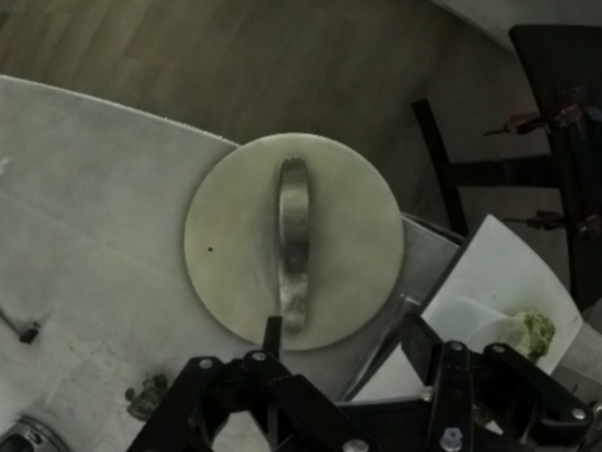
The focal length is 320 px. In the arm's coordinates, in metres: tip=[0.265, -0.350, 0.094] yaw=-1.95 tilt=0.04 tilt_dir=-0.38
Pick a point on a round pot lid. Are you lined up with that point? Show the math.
Round pot lid: at (319, 244)
Going straight down, the gripper lands at: (320, 270)
Offset right in the picture ≈ -0.001 m
Offset up in the picture ≈ 0.024 m
Picture right, in the arm's axes = (cos(yaw), sin(yaw)) = (cos(-1.95), sin(-1.95)) = (-0.370, -0.929)
Picture up, in the arm's axes = (-sin(yaw), cos(yaw)) = (0.929, -0.370)
Move = offset right × picture right + offset up × picture up = -0.001 × (-0.370, -0.929) + 0.024 × (0.929, -0.370) = (0.023, -0.008) m
Target = tip + move = (0.265, -0.350) + (0.023, -0.008) = (0.288, -0.358) m
Length of the move = √(0.023² + (-0.008)²) = 0.024 m
Lined up (within 0.02 m)? 0.024 ≥ 0.02, so no
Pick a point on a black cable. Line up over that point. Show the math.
Black cable: at (28, 332)
Going straight down, the gripper lands at: (320, 270)
Offset right in the picture ≈ -0.364 m
Offset up in the picture ≈ -0.087 m
Picture right, in the arm's axes = (cos(yaw), sin(yaw)) = (cos(-1.95), sin(-1.95)) = (-0.370, -0.929)
Picture up, in the arm's axes = (-sin(yaw), cos(yaw)) = (0.929, -0.370)
Move = offset right × picture right + offset up × picture up = -0.364 × (-0.370, -0.929) + (-0.087) × (0.929, -0.370) = (0.054, 0.370) m
Target = tip + move = (0.265, -0.350) + (0.054, 0.370) = (0.319, 0.020) m
Length of the move = √(0.054² + 0.370²) = 0.374 m
Lined up before moving (within 0.02 m)? 0.374 ≥ 0.02, so no
